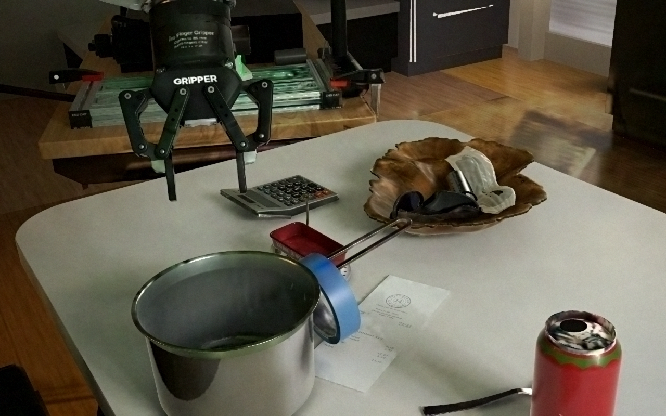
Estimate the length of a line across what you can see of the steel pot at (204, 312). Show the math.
Physical span: about 15.2 cm
Edge pixels: (141, 333), (313, 333)
Span in pixels = 313 - 141 = 172 px
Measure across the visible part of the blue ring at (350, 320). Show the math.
Physical span: about 8.8 cm
Edge pixels: (321, 254), (341, 341)
Span in pixels = sqrt((341 - 321)^2 + (341 - 254)^2) = 89 px
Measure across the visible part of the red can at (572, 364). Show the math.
Physical span: about 6.4 cm
Edge pixels: (534, 361), (620, 368)
Span in pixels = sqrt((620 - 534)^2 + (368 - 361)^2) = 86 px
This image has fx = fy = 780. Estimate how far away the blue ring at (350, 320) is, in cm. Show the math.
Depth = focal length * physical span / span in pixels = 780 * 8.8 / 89 = 77.1 cm
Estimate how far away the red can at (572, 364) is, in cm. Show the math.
Depth = focal length * physical span / span in pixels = 780 * 6.4 / 86 = 58.0 cm
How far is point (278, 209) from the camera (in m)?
1.080
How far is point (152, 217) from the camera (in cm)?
112.1
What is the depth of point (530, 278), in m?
0.919
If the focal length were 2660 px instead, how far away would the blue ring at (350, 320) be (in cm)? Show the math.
Depth = focal length * physical span / span in pixels = 2660 * 8.8 / 89 = 263.0 cm
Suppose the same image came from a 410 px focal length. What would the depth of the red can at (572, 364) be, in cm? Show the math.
Depth = focal length * physical span / span in pixels = 410 * 6.4 / 86 = 30.5 cm
